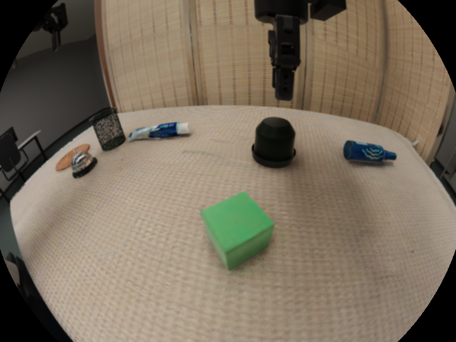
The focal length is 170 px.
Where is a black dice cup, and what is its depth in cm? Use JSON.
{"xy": [271, 146], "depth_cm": 25.8}
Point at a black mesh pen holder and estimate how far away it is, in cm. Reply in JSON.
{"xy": [104, 149], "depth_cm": 38.2}
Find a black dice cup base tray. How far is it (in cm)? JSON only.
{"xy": [271, 164], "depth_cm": 27.1}
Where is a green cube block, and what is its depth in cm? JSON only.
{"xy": [227, 224], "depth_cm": 14.1}
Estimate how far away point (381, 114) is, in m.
0.571
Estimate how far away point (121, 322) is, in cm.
9.4
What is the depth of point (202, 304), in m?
0.123
